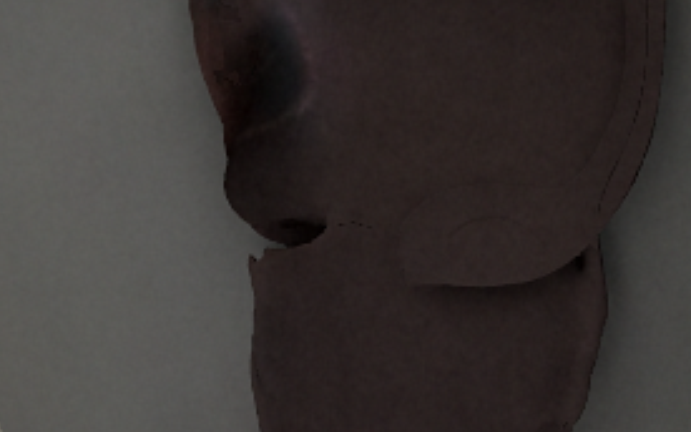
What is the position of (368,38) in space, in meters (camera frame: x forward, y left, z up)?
(0.332, -0.007, 0.053)

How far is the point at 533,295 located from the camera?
1.141 ft

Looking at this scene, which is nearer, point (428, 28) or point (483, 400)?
point (428, 28)

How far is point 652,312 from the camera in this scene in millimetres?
343

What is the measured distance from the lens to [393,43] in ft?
1.082

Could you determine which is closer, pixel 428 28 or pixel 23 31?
pixel 428 28

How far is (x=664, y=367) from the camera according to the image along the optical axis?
0.344 metres

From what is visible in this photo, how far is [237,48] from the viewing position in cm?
35.8

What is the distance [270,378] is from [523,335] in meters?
0.082

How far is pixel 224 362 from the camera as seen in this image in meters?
0.388

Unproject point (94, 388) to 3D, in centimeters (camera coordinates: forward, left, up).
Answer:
(40.4, 9.3, -6.4)

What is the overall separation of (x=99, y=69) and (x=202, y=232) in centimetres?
6.9

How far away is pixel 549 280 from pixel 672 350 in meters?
0.044

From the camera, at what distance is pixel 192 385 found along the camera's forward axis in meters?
0.392

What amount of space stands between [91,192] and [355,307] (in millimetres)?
113

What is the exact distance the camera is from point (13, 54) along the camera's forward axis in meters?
0.398

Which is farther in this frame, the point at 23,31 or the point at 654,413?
the point at 23,31
